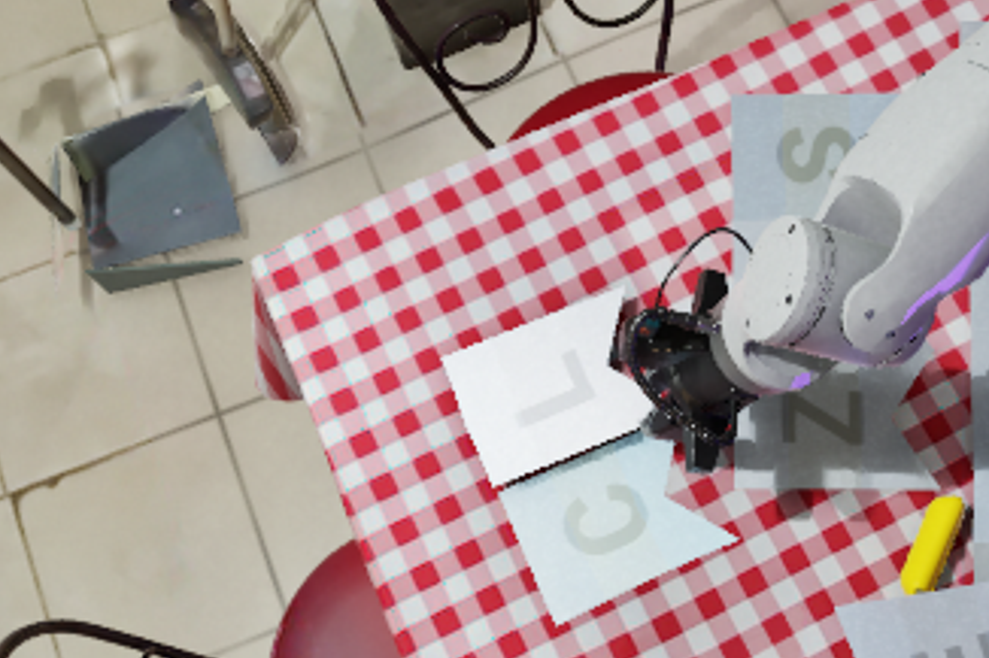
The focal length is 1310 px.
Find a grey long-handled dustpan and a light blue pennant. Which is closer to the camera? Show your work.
Grey long-handled dustpan: at (156, 153), depth ~ 200.6 cm
Light blue pennant: at (617, 529), depth ~ 102.1 cm
Compare the depths: 102.1 < 200.6
Closer: light blue pennant
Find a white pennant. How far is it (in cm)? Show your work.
Location: (568, 401)
Edges: (531, 321), (582, 450)
Size in the image = sqrt((582 - 531)**2 + (450 - 321)**2) = 139 px
Physical size ~ 11.5 cm
Depth = focal length * physical size / size in the image = 1310 * 11.5 / 139 = 108.4 cm
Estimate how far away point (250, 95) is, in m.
1.93
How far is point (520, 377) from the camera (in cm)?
103.7
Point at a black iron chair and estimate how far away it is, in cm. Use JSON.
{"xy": [608, 83], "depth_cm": 143.0}
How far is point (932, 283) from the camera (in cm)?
74.4
